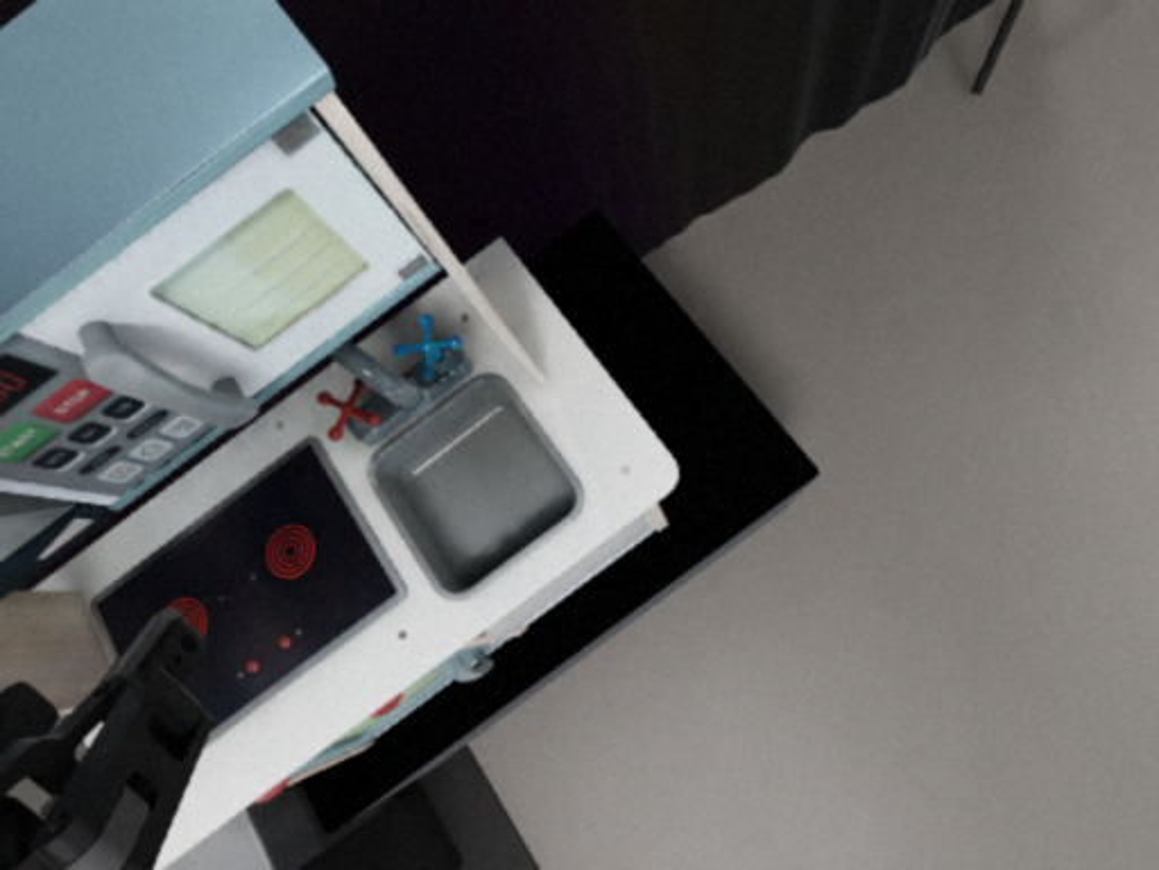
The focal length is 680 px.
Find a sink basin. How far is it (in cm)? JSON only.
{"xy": [460, 526], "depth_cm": 67.8}
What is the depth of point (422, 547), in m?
0.631
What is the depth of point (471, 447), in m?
0.695
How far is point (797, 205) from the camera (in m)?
1.477
